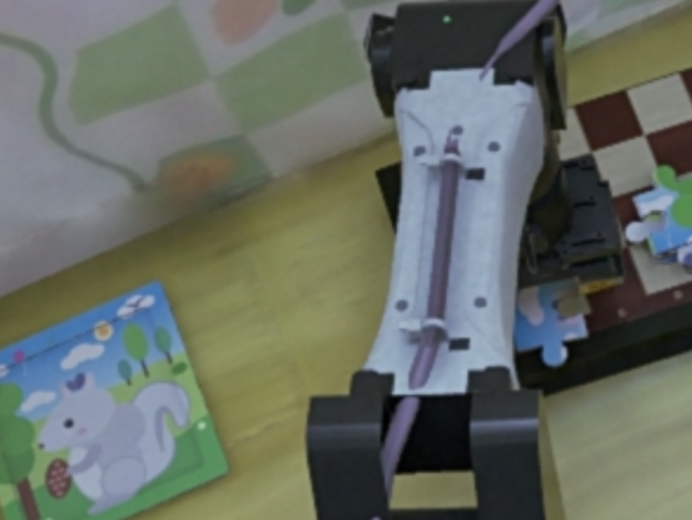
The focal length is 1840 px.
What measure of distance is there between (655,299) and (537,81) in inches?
13.20

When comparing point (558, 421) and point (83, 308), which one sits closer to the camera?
point (558, 421)

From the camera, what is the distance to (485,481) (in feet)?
2.274

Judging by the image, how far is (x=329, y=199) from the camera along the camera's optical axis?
4.138 feet

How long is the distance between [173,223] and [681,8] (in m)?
0.379

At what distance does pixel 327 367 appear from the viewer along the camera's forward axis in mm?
1208

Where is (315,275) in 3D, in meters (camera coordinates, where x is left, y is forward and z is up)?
(0.021, 1.239, -0.010)

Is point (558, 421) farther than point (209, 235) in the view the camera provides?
No

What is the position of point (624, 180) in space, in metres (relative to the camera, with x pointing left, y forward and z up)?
(-0.177, 1.166, 0.051)

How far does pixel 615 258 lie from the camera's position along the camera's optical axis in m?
1.013

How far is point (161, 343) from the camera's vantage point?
1240 mm

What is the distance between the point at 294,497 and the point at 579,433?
0.616 feet

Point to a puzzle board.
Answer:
(83, 395)

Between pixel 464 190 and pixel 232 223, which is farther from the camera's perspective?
pixel 232 223

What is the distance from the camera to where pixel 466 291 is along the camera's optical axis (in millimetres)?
738

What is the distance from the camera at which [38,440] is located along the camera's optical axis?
1.230 metres

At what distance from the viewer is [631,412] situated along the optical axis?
114.7 cm

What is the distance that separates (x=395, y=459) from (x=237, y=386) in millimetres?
516
